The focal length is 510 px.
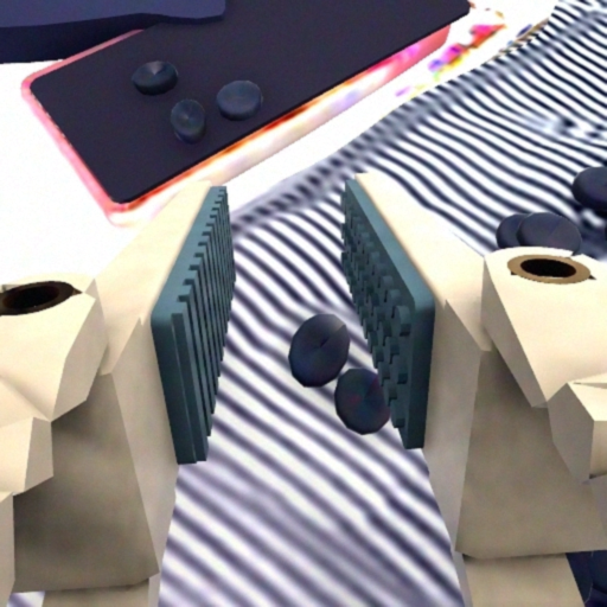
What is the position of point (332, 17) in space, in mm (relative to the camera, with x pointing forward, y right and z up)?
(188, 11, 105)

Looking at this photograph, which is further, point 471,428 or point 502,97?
point 502,97

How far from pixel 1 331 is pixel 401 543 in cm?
9.5

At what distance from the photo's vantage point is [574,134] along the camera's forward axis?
0.167 metres

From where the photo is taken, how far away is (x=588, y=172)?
0.142 meters

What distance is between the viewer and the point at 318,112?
17.0 centimetres

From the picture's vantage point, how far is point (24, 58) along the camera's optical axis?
19.0 cm

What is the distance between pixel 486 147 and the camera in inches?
6.47

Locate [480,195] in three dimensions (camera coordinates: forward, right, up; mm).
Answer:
(156, 54, 33)

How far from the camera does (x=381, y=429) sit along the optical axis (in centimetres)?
12.2

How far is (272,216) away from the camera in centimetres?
14.6

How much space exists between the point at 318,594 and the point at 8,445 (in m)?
0.091

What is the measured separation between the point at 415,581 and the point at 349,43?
16.7cm

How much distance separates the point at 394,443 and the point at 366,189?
0.205 feet

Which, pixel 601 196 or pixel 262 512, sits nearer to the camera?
pixel 262 512

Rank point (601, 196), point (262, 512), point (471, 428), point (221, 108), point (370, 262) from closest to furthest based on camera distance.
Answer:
point (471, 428)
point (370, 262)
point (262, 512)
point (601, 196)
point (221, 108)

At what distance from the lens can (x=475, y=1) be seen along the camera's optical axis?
208 mm
